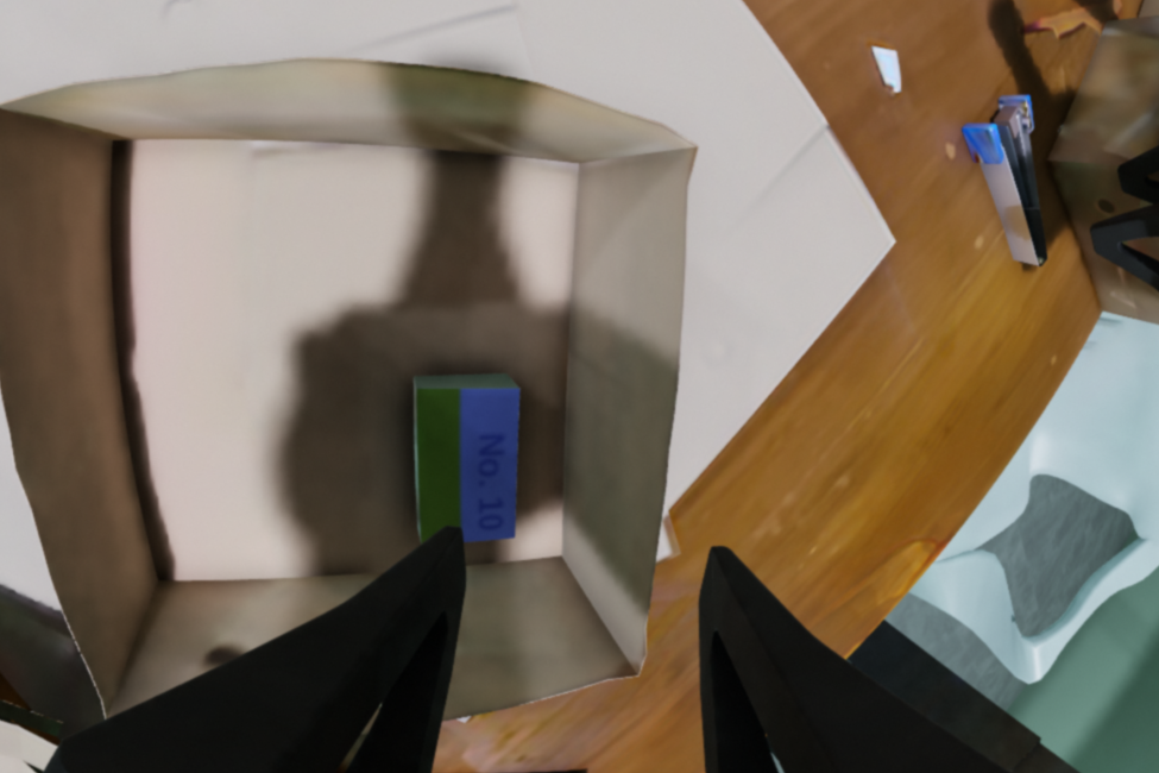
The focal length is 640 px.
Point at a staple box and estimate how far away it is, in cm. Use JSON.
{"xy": [472, 432], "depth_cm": 18.8}
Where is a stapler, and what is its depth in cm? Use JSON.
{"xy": [1016, 176], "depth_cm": 28.0}
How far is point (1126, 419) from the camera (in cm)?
82.0
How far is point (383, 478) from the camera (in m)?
0.197
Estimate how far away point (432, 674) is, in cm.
8.7
